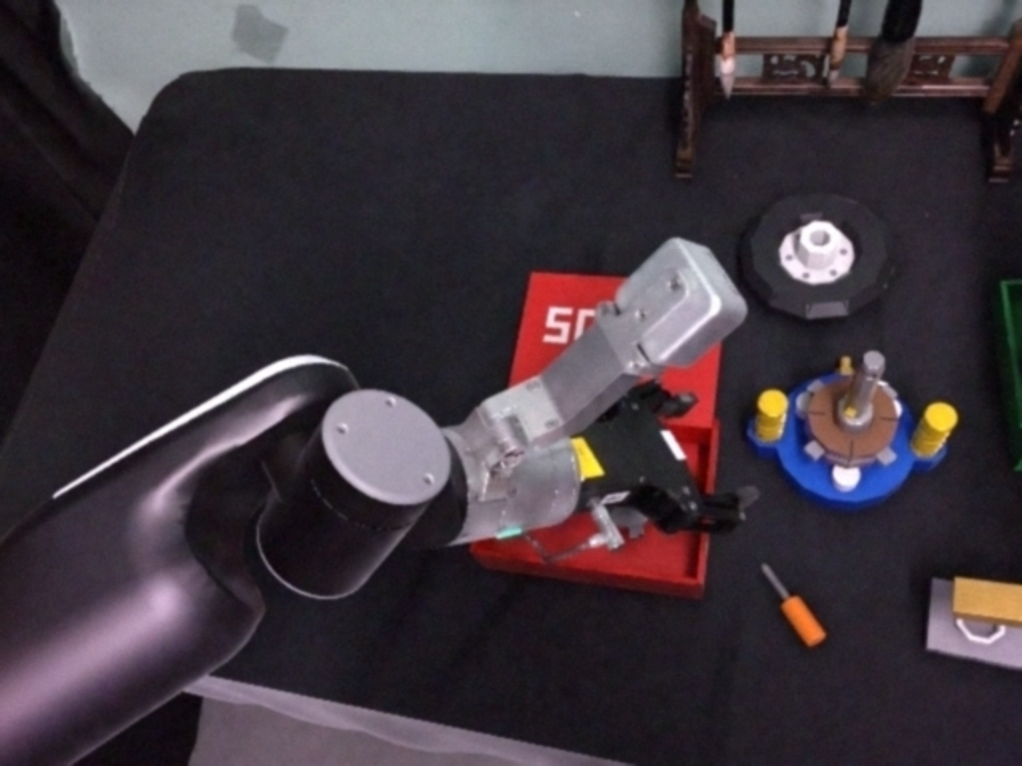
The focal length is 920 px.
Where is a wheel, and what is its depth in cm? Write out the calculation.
Pixel: (824, 240)
Edges: (741, 268), (894, 251)
Size in pixels = sqrt((894 - 741)^2 + (268 - 251)^2) = 154 px
Real size: about 11.7 cm
Depth = focal length * real size / size in pixels = 920 * 11.7 / 154 = 69.9 cm
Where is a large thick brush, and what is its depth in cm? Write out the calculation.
Pixel: (879, 77)
Edges: (872, 45), (911, 56)
Size in pixels = sqrt((911 - 872)^2 + (56 - 45)^2) = 41 px
Real size: about 3.0 cm
Depth = focal length * real size / size in pixels = 920 * 3.0 / 41 = 67.3 cm
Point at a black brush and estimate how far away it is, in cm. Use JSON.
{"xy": [728, 5], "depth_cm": 67.6}
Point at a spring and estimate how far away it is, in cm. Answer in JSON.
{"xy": [944, 417], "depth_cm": 61.0}
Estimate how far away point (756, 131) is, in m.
0.823
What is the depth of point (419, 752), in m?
1.370
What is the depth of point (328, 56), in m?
0.936
